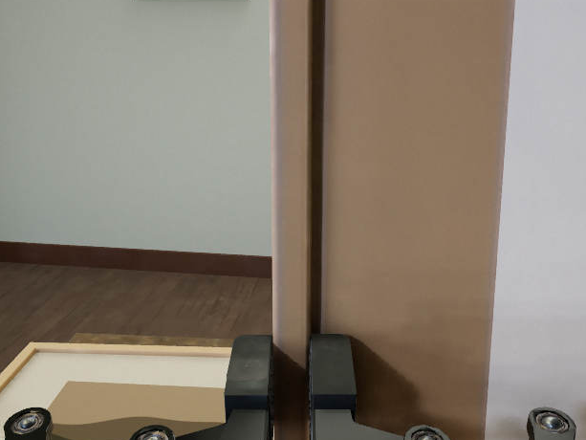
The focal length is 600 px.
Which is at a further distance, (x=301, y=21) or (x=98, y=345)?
(x=98, y=345)

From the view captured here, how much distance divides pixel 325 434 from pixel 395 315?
3.1 centimetres

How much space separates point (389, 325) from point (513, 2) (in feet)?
0.212

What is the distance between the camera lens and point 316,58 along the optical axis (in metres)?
0.110

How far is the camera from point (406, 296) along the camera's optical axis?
119mm

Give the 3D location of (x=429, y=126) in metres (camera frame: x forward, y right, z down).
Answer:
(0.112, 0.025, -0.017)

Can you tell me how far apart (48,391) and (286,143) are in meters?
0.440

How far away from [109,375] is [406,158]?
44.3cm

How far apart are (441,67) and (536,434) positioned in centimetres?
6.5

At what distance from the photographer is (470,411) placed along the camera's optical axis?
0.125 metres

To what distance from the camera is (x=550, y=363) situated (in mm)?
122

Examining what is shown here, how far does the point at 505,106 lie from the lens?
0.365 ft

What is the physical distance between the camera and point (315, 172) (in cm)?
11.4

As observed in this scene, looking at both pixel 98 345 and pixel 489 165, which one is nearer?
pixel 489 165

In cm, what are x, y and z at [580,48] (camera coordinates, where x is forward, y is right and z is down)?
(10.9, 5.2, -3.1)

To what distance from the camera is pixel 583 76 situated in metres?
0.110

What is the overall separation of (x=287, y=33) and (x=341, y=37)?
11 millimetres

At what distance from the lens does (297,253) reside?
114 millimetres

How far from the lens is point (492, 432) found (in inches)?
4.95

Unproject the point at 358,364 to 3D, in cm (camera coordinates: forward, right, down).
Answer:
(12.2, 1.3, 3.0)
